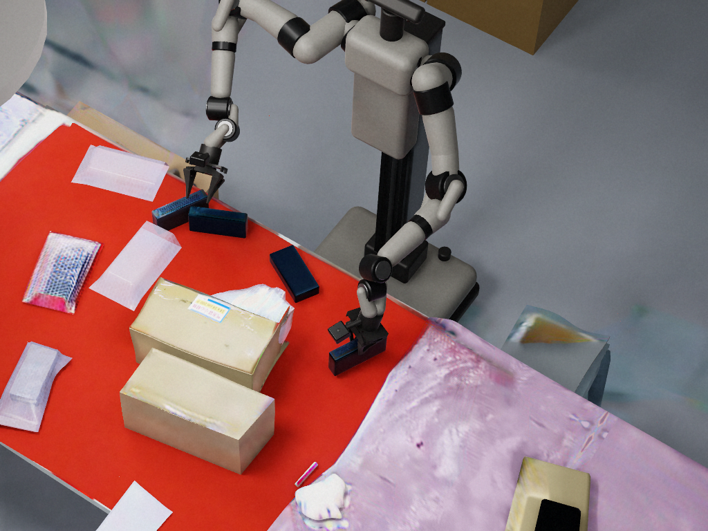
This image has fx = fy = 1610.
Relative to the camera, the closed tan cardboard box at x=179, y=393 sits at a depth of 12.6 feet.
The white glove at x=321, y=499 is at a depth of 12.6 feet.
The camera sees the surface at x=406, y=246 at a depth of 12.8 feet.
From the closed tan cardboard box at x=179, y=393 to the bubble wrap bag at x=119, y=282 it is 1.5 feet.
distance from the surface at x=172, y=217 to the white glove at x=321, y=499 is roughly 3.0 feet
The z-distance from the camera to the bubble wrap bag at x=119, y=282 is 13.7 feet.
